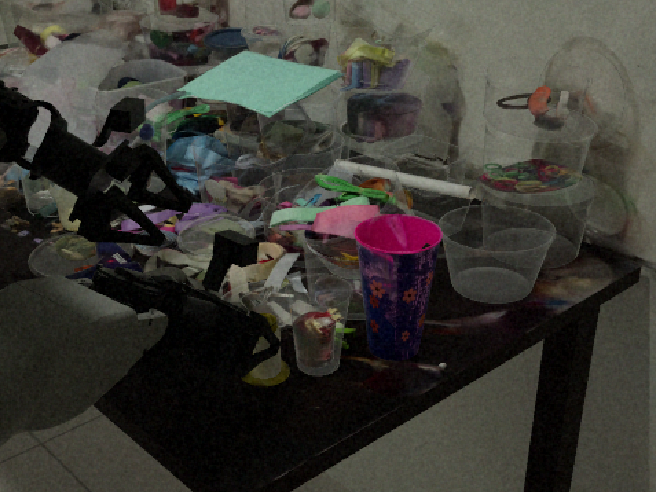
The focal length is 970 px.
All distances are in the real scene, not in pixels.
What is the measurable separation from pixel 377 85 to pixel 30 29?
0.91m

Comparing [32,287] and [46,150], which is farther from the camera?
[46,150]

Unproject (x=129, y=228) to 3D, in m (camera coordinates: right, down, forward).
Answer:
(-0.285, -0.025, 1.385)

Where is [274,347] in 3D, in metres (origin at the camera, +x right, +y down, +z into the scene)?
(-0.057, 0.108, 1.036)

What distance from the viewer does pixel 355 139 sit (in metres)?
1.45

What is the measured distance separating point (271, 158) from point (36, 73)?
22.15 inches

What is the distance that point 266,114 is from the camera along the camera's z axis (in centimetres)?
133.7

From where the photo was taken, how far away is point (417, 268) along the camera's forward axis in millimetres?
1049

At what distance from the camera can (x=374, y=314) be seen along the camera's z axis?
108.9 cm

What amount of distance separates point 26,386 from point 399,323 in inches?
19.00

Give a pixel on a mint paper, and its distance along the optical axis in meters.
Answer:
(278, 83), 1.414 meters

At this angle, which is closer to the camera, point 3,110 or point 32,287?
point 32,287

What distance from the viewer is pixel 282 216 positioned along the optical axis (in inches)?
46.87

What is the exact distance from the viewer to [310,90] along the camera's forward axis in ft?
4.56

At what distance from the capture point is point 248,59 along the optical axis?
1512 millimetres

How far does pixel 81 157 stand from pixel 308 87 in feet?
1.44

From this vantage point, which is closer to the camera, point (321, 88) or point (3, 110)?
point (3, 110)

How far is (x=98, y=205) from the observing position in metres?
1.00
